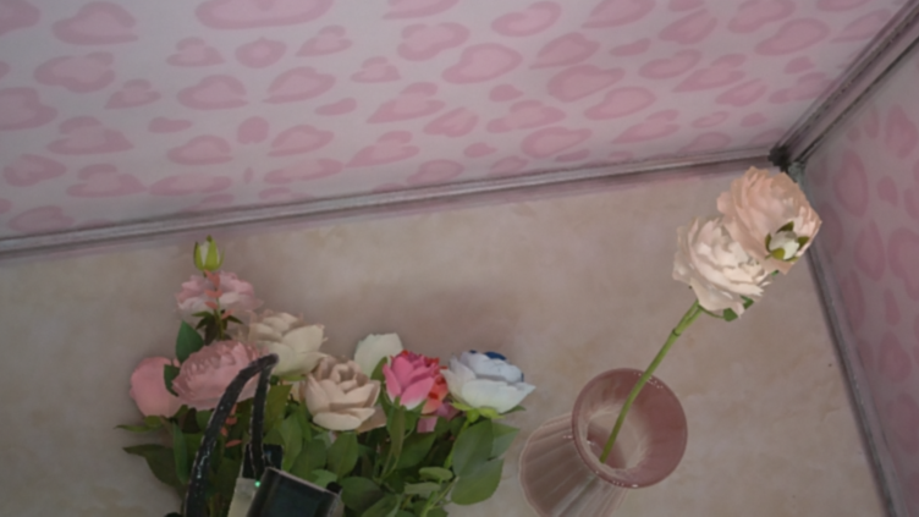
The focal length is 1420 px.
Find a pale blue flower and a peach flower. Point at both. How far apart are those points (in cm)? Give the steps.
Pale blue flower: at (467, 381), depth ≈ 126.9 cm
Peach flower: at (781, 216), depth ≈ 97.4 cm
Difference in the image plane ≈ 28.3 cm
Depth difference = 126.9 − 97.4 = 29.5 cm
Distance = √(difference in the image plane² + depth difference²) = √(28.3² + 29.5²) = 40.9 cm
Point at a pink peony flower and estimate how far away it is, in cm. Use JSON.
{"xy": [201, 373], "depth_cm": 119.8}
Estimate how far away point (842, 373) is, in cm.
147.6
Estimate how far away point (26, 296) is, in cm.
130.8
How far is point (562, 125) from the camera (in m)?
1.403
